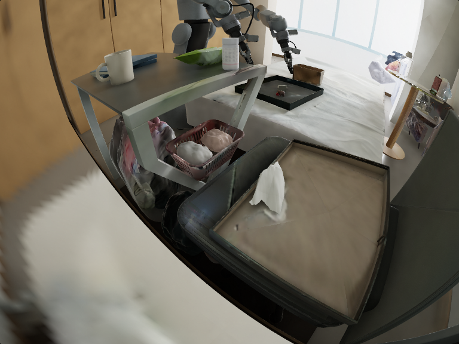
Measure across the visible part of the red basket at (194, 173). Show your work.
Physical span: about 13.6 cm
Edge pixels: (194, 127), (222, 164)
Apparent span = sqrt((222 - 194)^2 + (164 - 127)^2) = 46 px
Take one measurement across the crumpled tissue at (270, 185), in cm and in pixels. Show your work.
Physical span: about 7.1 cm
Edge pixels: (257, 180), (284, 190)
Apparent span = sqrt((284 - 257)^2 + (190 - 180)^2) = 29 px
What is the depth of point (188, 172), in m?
0.506
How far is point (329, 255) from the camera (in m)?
0.315
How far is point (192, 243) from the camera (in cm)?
63.3
